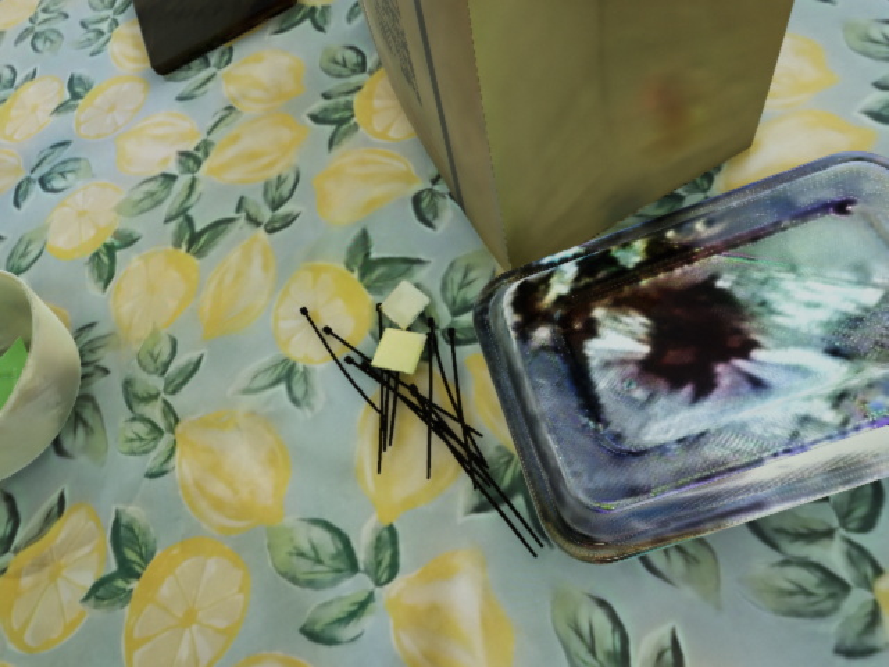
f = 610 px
> How broad is the small pale yellow square at (393, 357) in cm?
2.7 cm.
> The small pale yellow square at (393, 357) — depth in cm?
35.7 cm.
> How far away from the viewer does the thin black stick at (461, 417) sit in cm?
33.4 cm.
